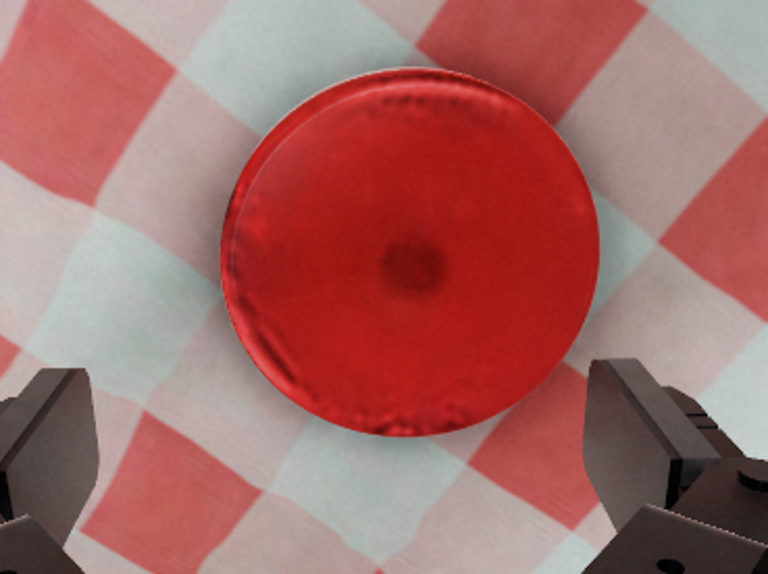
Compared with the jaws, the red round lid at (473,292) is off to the right.
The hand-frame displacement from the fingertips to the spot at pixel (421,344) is 2.1cm to the right, 1.6cm down and 6.7cm forward.
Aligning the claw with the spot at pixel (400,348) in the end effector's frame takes 1.6cm to the right and 1.7cm down.
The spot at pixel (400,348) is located 7.1cm from the end effector's fingertips.
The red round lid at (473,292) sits 21.8cm from the camera.
